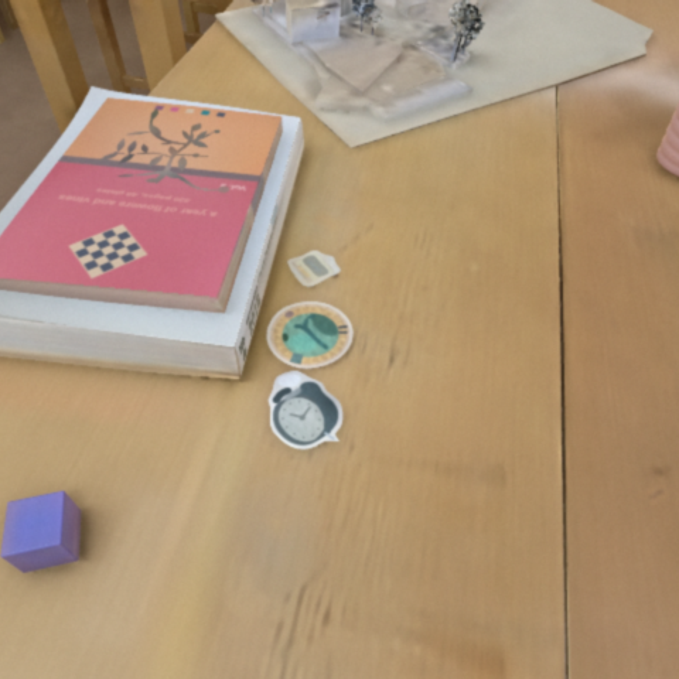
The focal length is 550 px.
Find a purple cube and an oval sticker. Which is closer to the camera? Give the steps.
Purple cube: pixel (37, 519), depth ≈ 28.7 cm
Oval sticker: pixel (311, 338), depth ≈ 40.4 cm
Depths: 28.7 < 40.4
Closer: purple cube
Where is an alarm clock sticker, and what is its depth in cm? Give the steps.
Location: (296, 401)
Edges: (270, 410), (342, 410)
Size in the image = 342 - 270 = 72 px
Physical size ≈ 4.8 cm
Depth = focal length × physical size / size in the image = 550 × 4.8 / 72 = 36.7 cm
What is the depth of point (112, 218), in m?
0.399
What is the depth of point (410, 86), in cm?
62.3
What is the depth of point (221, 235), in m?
0.393
